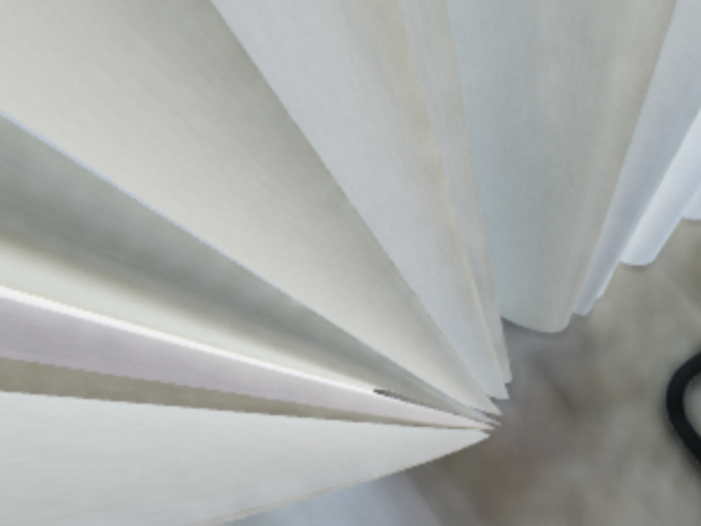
Looking at this photo, is pixel <658, 444> or pixel <586, 248> farther from where the picture was taken? Answer: Pixel <658, 444>
Tell which is farther away: pixel <8, 199> or pixel <400, 181>. Answer: Pixel <400, 181>
Estimate the depth separation of pixel <644, 21> relative to pixel <252, 160>. Answer: 10.1 cm
If you stretched a string from pixel <644, 21> straight to pixel <8, 199>, how long would it be? Answer: 20.7 cm
Please verify whether the lens is less than 34 cm from pixel <619, 432>. Answer: No
